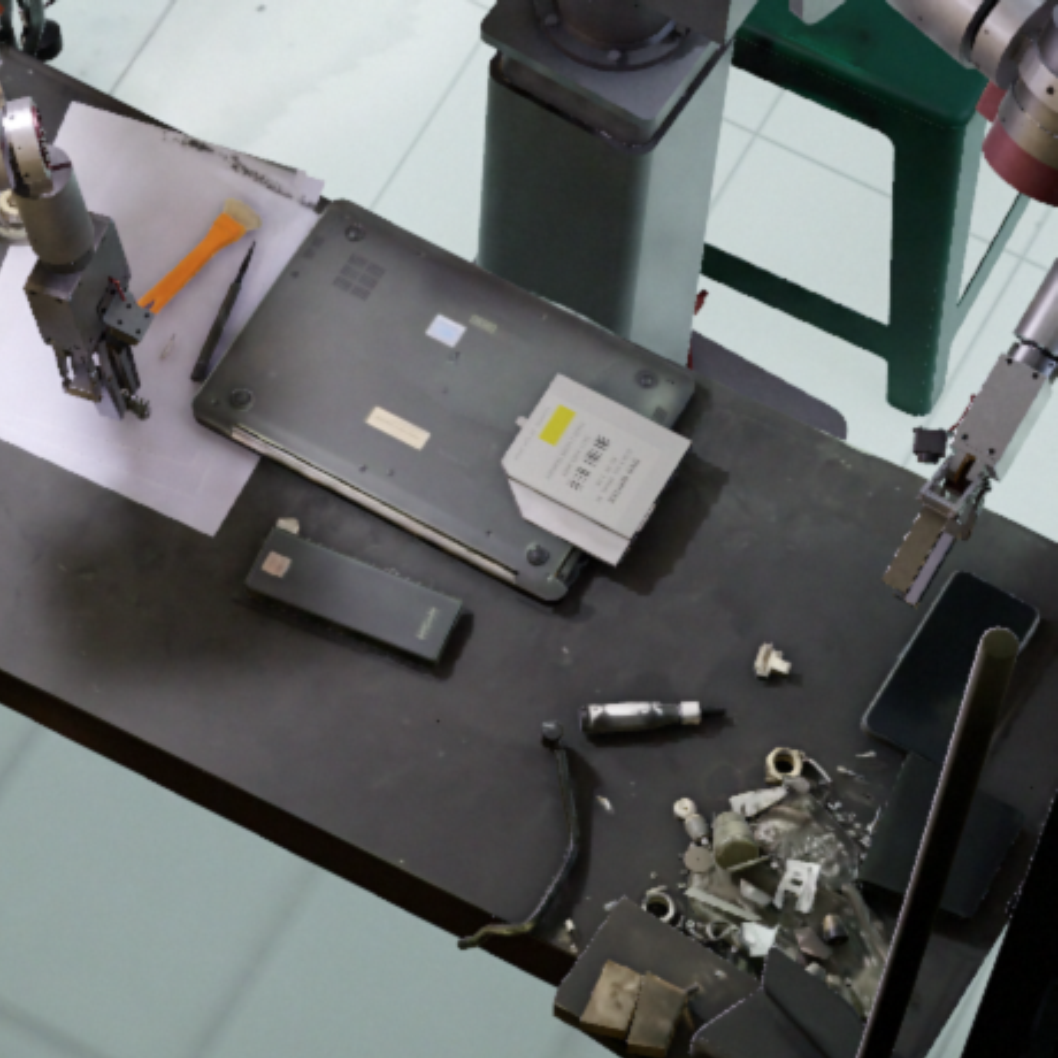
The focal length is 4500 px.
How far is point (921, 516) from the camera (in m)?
3.388
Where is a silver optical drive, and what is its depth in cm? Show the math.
Location: (576, 495)
Edge pixels: (519, 434), (655, 505)
Apparent size = sqrt((655 - 519)**2 + (505 - 434)**2) = 153 px
True size ~ 12.5 cm
Distance = focal length * true size / apparent size = 4500 * 12.5 / 153 = 367.6 cm
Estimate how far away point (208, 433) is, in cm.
367.6
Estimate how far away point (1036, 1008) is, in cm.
310.0
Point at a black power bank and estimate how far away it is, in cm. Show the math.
Location: (376, 610)
Edge pixels: (257, 558), (450, 636)
Apparent size = sqrt((450 - 257)**2 + (636 - 558)**2) = 208 px
True size ~ 16.8 cm
Distance = focal length * true size / apparent size = 4500 * 16.8 / 208 = 363.5 cm
